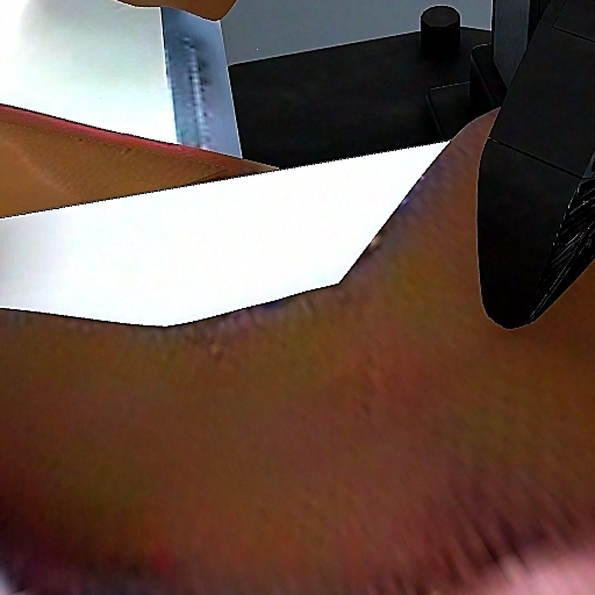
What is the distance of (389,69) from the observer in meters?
1.19

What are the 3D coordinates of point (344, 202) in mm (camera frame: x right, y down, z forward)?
(17, -34, 323)

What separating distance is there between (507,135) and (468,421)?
0.07m

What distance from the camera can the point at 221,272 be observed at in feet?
1.01

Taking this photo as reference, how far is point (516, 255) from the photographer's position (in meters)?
0.23

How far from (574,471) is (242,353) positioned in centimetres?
10.5

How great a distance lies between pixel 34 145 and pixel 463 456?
0.28 metres

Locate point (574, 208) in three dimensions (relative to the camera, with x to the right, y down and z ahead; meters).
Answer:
(0.067, -0.022, 0.217)

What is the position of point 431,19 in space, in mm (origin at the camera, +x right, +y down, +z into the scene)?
(176, -365, 1171)

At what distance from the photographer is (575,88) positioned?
210 mm

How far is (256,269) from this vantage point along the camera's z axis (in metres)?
0.31

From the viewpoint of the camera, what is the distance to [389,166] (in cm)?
33.2

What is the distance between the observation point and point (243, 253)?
0.31m

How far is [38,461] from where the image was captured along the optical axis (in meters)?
0.25

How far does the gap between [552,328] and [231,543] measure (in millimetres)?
105

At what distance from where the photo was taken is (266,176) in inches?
13.26

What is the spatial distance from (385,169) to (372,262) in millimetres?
58
